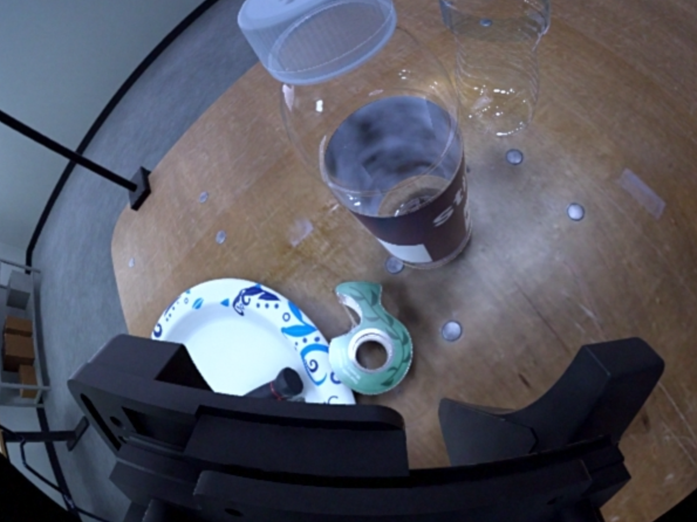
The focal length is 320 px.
1. Operator question: is the spot at pixel 668,144 on the right of the gripper? Yes or no?
yes
2. Gripper needs to go left or right to reach the spot at pixel 262,307?
left
3. The green tape dispenser near 362,296: nearer than 5 cm to the end effector's fingertips? Yes or no?
no
4. How far forward is the spot at pixel 262,307, measured from the fingertips along where the gripper points (centimeters)?
9.5 cm
5. 13 cm forward along the gripper axis — would that still leave it short of the spot at pixel 668,144? Yes or no?
no
